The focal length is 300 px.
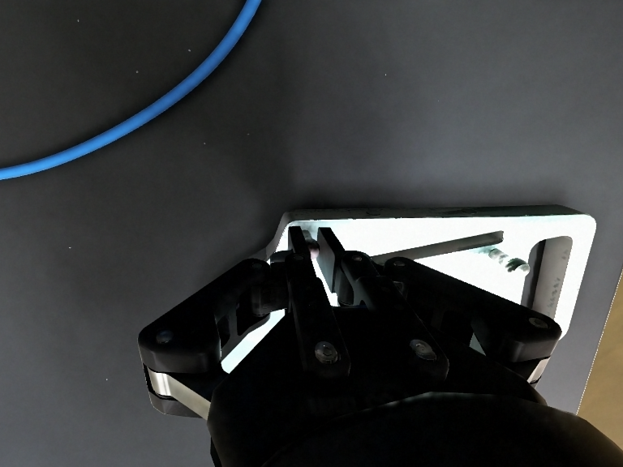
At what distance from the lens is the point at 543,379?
1.054ft

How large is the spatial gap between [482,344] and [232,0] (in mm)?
190

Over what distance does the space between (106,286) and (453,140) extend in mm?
259

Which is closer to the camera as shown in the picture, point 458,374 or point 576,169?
point 458,374

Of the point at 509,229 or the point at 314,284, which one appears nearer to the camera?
the point at 314,284

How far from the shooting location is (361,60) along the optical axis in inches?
6.86

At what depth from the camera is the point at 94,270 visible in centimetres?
19.4

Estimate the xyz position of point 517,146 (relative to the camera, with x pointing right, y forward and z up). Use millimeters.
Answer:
(133, 214, 58)

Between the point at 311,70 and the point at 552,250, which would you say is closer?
the point at 311,70

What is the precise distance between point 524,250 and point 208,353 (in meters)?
0.226

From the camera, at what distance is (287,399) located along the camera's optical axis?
7.0 centimetres

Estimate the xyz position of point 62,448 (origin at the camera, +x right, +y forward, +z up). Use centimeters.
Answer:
(-24.0, 25.9, -20.7)

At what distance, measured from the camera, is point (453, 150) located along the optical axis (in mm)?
207

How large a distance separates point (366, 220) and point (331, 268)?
0.057m

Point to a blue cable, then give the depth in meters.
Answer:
(238,23), 0.150 meters

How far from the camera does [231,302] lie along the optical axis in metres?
0.104

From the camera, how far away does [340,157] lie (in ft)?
0.639

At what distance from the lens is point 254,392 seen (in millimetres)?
71
